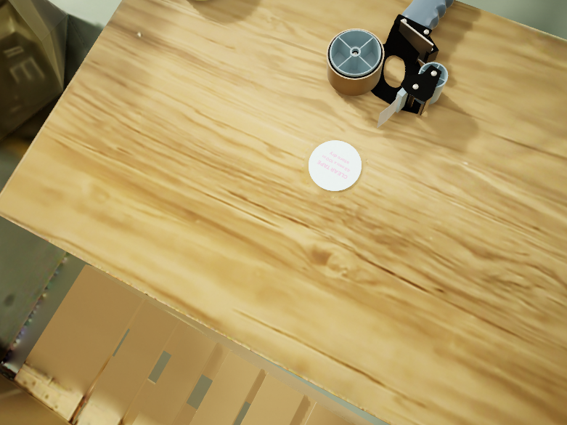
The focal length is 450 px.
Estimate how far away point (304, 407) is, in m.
1.151
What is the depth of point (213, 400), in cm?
115.3
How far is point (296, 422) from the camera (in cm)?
114.4
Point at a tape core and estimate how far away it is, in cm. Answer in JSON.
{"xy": [357, 88], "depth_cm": 64.7}
